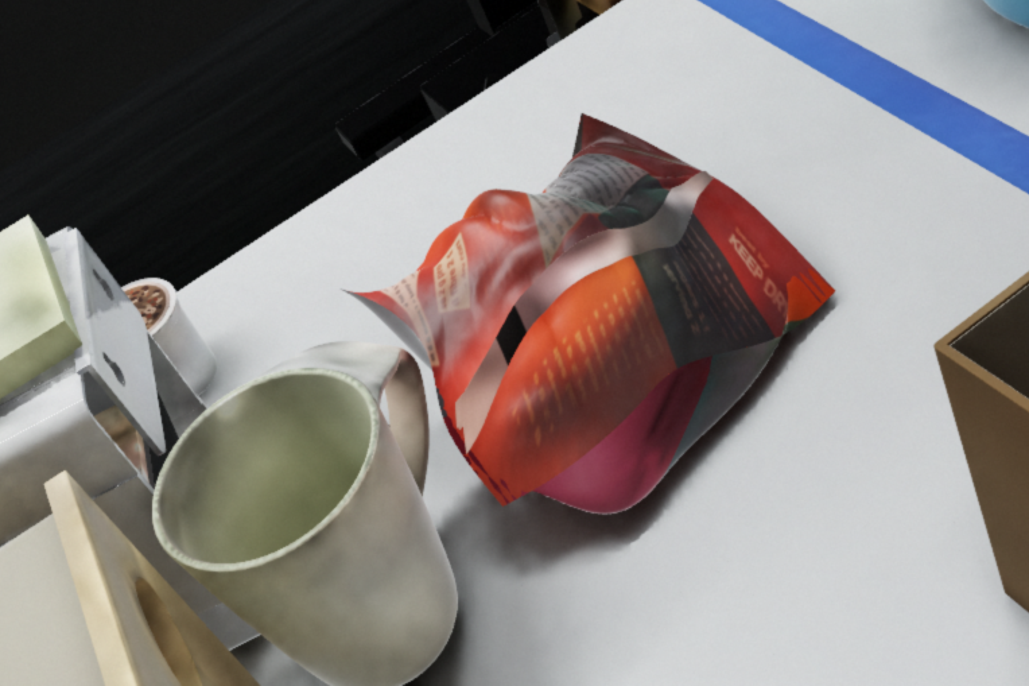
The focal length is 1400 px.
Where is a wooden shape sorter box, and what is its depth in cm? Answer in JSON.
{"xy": [109, 588], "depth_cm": 39.5}
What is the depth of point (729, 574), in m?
0.484
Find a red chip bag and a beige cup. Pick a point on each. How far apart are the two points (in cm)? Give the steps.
Red chip bag: at (591, 286), depth ≈ 51.6 cm
Beige cup: at (338, 514), depth ≈ 43.1 cm
Difference in the image plane ≈ 11.0 cm
Depth difference = 51.6 - 43.1 = 8.5 cm
Straight-line distance = sqrt(difference in the image plane^2 + depth difference^2) = sqrt(11.0^2 + 8.5^2) = 13.9 cm
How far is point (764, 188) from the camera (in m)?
0.615
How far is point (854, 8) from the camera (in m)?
0.681
